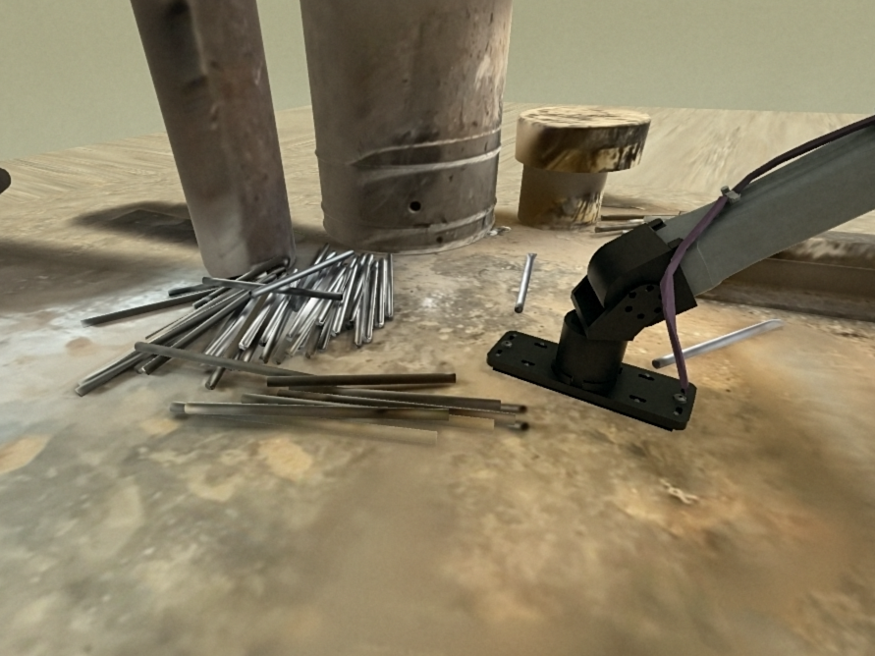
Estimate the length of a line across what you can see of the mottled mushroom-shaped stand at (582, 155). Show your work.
Physical span ≈ 23.2 cm
Endpoints: (582, 106), (582, 229)
Apparent span = 229 - 106 = 123 px
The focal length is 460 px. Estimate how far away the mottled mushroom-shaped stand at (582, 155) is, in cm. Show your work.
Depth = focal length · physical span / apparent span = 460 · 23.2 / 123 = 86.8 cm
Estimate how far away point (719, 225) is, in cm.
37.2
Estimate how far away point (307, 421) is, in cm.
44.7
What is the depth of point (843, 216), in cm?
35.4
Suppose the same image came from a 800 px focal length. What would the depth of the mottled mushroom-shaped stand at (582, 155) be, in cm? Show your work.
Depth = focal length · physical span / apparent span = 800 · 23.2 / 123 = 150.9 cm
